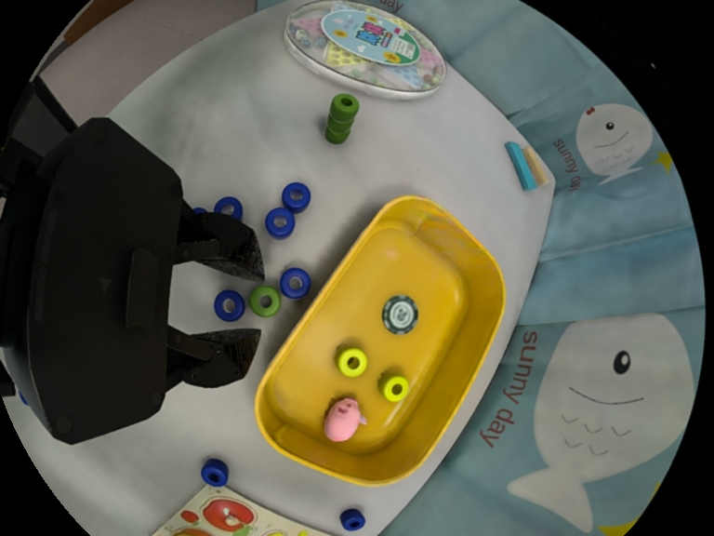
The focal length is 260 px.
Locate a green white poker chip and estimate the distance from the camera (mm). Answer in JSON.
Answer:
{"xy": [405, 317], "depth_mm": 260}

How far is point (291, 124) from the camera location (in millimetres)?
258

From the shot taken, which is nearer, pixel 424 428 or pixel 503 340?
pixel 424 428

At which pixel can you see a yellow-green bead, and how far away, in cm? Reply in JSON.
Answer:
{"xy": [353, 370], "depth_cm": 21.9}

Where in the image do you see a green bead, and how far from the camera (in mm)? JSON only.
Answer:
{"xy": [255, 301], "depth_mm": 204}

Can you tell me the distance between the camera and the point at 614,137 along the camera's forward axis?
0.29 m

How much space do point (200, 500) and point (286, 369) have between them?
19.0cm

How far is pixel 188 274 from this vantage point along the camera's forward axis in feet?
0.67

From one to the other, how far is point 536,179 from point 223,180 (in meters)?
0.51

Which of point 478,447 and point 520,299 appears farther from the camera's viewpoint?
point 520,299

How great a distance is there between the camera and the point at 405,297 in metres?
0.26

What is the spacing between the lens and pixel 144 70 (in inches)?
32.12

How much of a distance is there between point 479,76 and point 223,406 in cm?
64.5

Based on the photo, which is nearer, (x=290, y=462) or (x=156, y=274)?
(x=156, y=274)

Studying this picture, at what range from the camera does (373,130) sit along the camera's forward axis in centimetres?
29.0

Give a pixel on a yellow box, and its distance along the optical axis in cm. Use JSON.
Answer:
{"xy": [287, 409], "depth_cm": 21.3}

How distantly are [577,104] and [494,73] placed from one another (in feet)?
0.62

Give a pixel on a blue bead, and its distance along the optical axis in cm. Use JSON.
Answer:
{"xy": [350, 518], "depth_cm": 19.3}

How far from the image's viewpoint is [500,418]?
0.822 feet

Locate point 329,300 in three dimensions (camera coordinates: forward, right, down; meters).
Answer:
(0.242, -0.026, 0.030)

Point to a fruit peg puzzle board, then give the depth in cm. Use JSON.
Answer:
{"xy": [277, 518], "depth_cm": 18.0}

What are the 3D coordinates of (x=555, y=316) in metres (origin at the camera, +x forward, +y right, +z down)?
(0.342, 0.332, 0.082)

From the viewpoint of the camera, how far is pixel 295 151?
0.26m
